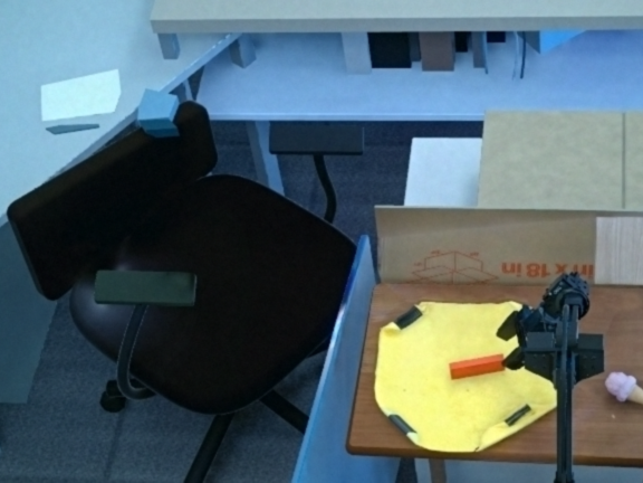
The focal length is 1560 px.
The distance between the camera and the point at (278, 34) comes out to 11.4 ft.
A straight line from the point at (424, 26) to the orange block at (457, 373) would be 2.8 ft long.
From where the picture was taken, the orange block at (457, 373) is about 8.1 ft away.
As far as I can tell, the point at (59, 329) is 11.8 ft from the camera.
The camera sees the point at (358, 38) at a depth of 10.7 ft.
